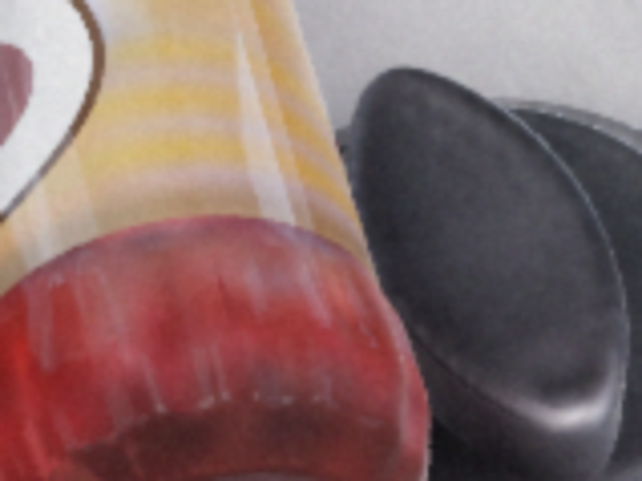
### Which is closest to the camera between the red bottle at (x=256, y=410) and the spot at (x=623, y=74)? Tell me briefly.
The red bottle at (x=256, y=410) is the nearer one.

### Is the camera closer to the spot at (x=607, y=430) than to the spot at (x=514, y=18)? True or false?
true

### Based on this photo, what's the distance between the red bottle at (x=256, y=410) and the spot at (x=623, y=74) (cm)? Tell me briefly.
Around 8.2 centimeters, point to point.

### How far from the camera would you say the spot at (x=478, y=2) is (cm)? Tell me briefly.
Somewhere near 19.7 centimeters.

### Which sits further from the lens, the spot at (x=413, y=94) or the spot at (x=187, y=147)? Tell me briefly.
I think the spot at (x=413, y=94).

